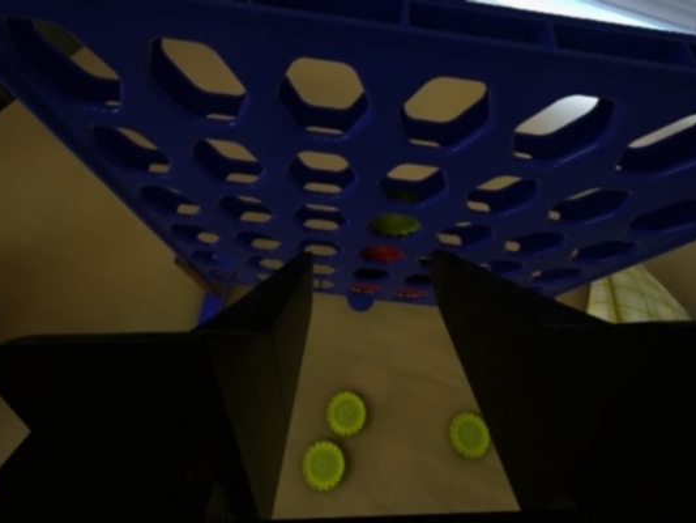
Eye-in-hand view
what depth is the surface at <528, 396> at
around 0.065 m
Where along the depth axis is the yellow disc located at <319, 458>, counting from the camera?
around 0.239 m
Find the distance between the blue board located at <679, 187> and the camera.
around 0.105 m
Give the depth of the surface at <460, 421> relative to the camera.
around 0.259 m
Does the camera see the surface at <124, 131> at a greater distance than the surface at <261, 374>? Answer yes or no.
yes
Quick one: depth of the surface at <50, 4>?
around 0.067 m
